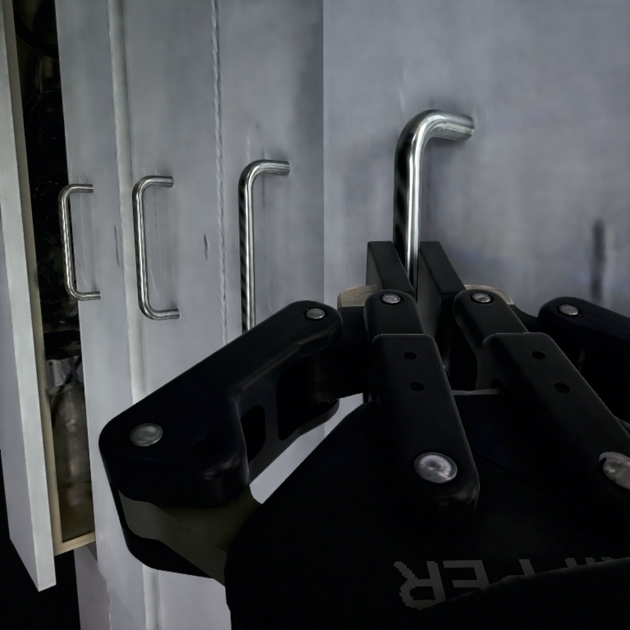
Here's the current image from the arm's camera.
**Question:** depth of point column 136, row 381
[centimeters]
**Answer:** 49.2 centimeters.

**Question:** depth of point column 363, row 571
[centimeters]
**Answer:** 6.8 centimeters.

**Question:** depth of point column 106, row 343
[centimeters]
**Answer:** 52.8 centimeters.

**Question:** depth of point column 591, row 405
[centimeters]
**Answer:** 8.6 centimeters.

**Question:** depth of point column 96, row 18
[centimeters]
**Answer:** 45.8 centimeters.

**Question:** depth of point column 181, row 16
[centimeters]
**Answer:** 37.3 centimeters.

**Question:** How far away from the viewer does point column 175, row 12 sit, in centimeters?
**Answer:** 37.8 centimeters.

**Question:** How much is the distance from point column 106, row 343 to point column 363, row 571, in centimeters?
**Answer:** 50.5 centimeters.

